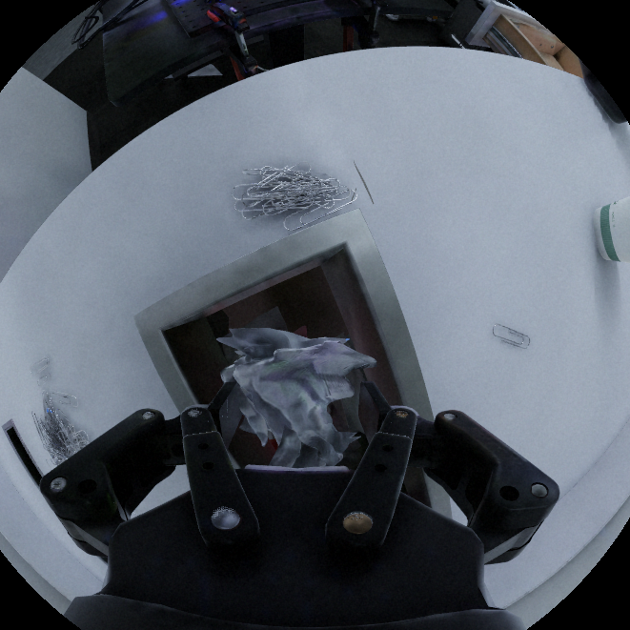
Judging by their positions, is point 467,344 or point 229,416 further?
point 467,344

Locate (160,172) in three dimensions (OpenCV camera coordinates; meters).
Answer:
(-0.105, -0.099, 0.140)

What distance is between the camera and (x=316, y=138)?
0.467 ft

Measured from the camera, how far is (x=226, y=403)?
0.347ft

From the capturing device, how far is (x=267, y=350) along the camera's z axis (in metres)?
0.104

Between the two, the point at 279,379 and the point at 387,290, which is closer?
the point at 279,379

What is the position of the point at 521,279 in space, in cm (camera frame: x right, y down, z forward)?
(16.1, -2.8, 15.8)

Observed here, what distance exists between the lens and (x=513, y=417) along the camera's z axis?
17.3 centimetres

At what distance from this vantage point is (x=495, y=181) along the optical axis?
14.9cm

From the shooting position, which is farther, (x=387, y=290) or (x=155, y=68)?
(x=155, y=68)

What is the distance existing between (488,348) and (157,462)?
21.0cm

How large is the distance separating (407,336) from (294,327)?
0.446m

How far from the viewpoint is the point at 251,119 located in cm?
13.8

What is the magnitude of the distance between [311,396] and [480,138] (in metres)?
0.221

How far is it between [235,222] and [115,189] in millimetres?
106

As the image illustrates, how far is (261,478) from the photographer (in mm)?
59

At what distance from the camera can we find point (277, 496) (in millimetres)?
53
